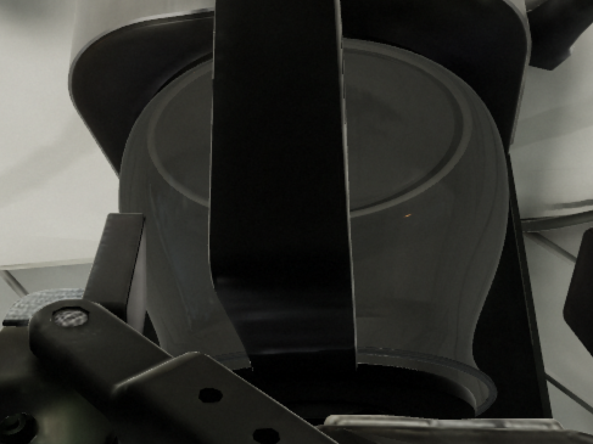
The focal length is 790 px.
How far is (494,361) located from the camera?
0.909 feet

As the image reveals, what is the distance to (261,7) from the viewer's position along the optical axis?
16.4 centimetres

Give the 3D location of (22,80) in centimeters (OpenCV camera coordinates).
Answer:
(-11.0, -5.7, 30.9)

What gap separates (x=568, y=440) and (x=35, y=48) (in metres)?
0.253

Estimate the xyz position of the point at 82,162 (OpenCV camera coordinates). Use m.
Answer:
(-0.101, -0.028, 0.364)

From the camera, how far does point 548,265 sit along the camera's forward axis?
41.7 cm

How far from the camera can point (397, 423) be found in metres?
0.097

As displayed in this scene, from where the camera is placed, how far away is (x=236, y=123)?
0.151m

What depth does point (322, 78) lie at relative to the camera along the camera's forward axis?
15.4cm

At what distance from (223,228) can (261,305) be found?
0.018 metres

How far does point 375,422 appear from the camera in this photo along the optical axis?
9.7 centimetres

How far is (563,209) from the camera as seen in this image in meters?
0.423

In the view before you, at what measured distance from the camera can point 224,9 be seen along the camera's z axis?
0.164 m

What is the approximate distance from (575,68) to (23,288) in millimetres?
318

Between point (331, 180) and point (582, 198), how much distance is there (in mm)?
302

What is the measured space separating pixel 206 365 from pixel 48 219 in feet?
1.130

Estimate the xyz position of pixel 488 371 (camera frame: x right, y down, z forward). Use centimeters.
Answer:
(6.6, 5.2, 27.8)
